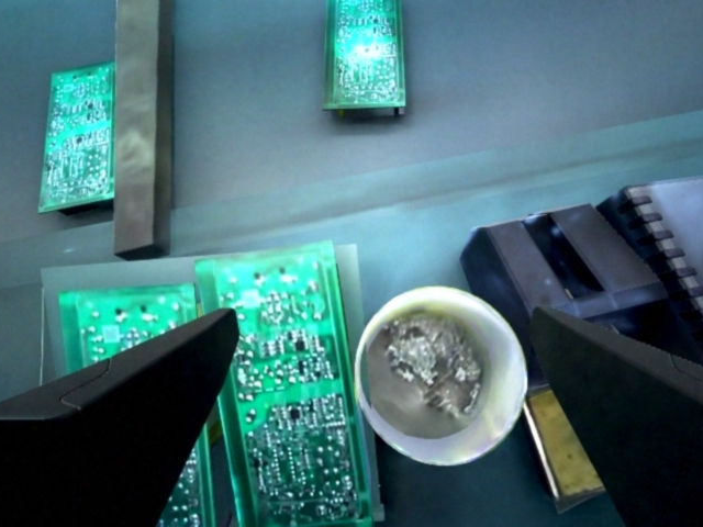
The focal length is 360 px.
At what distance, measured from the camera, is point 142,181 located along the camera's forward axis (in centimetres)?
34.9

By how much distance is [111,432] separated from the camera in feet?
0.210

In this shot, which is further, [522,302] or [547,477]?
[547,477]

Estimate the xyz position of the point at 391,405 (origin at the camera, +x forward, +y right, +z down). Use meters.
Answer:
(0.258, 0.030, 0.102)

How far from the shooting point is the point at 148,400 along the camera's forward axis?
0.237ft

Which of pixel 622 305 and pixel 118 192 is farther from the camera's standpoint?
pixel 118 192

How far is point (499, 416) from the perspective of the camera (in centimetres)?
21.5

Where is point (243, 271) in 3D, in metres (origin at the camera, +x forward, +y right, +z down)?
(0.223, -0.064, 0.005)

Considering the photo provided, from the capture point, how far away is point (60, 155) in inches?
14.94

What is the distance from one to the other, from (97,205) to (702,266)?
1.598ft

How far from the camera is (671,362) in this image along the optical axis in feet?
0.214

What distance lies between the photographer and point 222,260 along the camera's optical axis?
223mm

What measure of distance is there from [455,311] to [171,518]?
0.229 m

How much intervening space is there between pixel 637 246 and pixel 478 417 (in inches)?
5.96

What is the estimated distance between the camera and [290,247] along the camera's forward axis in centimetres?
22.0

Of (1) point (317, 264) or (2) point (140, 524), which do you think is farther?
(1) point (317, 264)

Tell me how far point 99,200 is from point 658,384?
42.2cm
